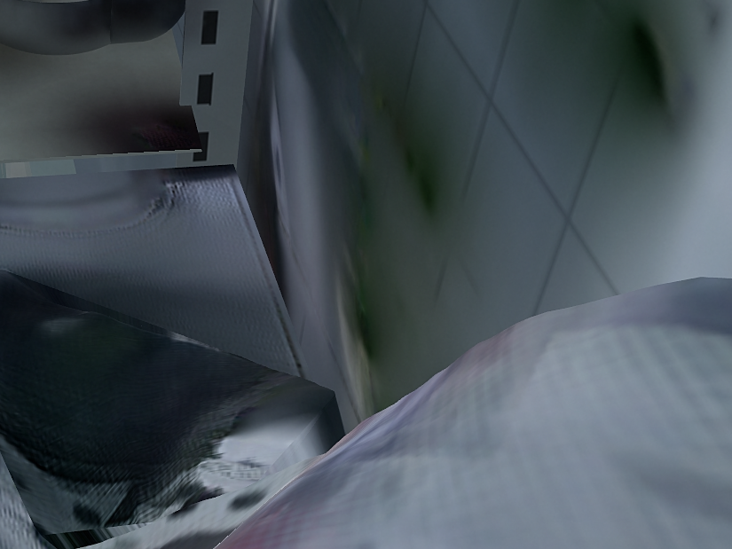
Q: Please tell me the depth of pixel (129, 484) as seen from the camera.
A: From the lens, pixel (129, 484) is about 432 millimeters away.
Q: Please tell me the depth of pixel (159, 415) as seen from the camera.
A: From the lens, pixel (159, 415) is about 453 millimeters away.
Q: Please tell me the depth of pixel (56, 42) as seen from the camera.
A: From the lens, pixel (56, 42) is about 649 millimeters away.
Q: Please tell me the depth of pixel (52, 370) as seen from the camera.
A: From the lens, pixel (52, 370) is about 493 millimeters away.
Q: Please tell me the depth of pixel (114, 525) as seen from the camera.
A: From the lens, pixel (114, 525) is about 428 millimeters away.
Q: Please tell me the depth of pixel (83, 515) as seen from the camera.
A: From the lens, pixel (83, 515) is about 444 millimeters away.
Q: How far away from the viewer does pixel (104, 472) sit?
A: Relative to the camera, pixel (104, 472) sits at a depth of 447 millimeters.
